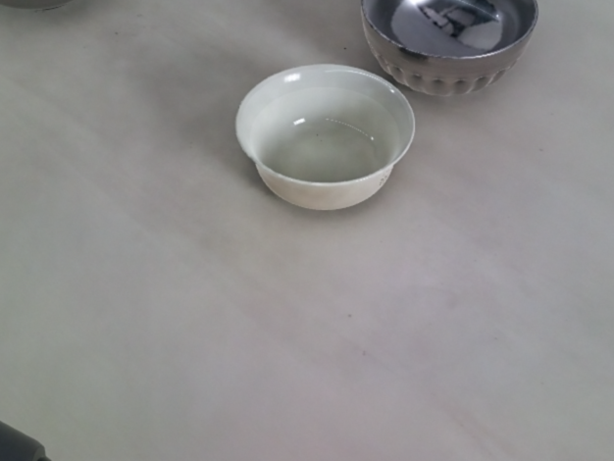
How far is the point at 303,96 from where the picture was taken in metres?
0.722

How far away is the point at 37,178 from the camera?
28.04 inches

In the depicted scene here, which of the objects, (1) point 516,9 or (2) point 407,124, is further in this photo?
(1) point 516,9

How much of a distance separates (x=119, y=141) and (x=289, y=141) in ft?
0.439

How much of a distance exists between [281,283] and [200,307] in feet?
0.188

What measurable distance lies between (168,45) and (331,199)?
25.1 cm

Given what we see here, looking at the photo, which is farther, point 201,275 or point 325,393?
point 201,275

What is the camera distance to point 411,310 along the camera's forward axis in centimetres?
62.9

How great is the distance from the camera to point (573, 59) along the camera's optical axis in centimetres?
80.2

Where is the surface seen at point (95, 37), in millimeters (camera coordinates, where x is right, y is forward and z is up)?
(-184, 826, 168)

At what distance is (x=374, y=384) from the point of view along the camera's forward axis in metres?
0.591

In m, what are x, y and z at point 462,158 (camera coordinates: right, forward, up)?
(0.119, 0.724, 0.055)

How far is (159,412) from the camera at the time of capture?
0.578m

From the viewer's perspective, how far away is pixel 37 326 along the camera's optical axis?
0.622 meters

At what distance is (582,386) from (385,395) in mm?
122

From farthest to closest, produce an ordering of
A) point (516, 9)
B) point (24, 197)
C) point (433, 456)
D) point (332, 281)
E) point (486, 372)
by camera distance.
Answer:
point (516, 9) > point (24, 197) > point (332, 281) > point (486, 372) > point (433, 456)

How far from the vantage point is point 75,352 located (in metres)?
0.608

